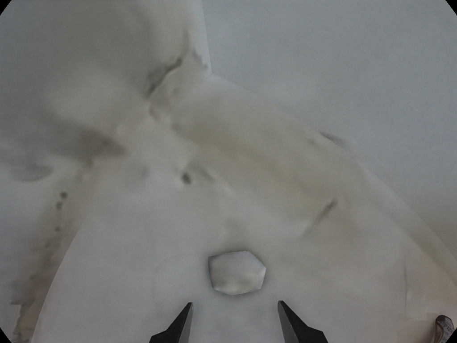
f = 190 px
Question: How far to the side of the end effector does the pale flat fragment lie? Tell me briefly.
Answer: Estimate: 6mm left.

Question: State the distance between the gripper fingertips and pixel column 243, row 30. Tell me briefly.
Answer: approx 166mm

Question: How big is the sideways gap from the hand to pixel column 67, row 178, and which way? Tell me briefly.
Answer: Probably 105mm left.

Question: How much farther forward along the approach axis is the pale flat fragment than the fingertips? Tell me briefly.
Answer: Close to 19mm.

Question: Forward distance along the approach axis, fingertips to pixel column 67, row 178? Answer in a sentence.
Answer: It's 6mm.

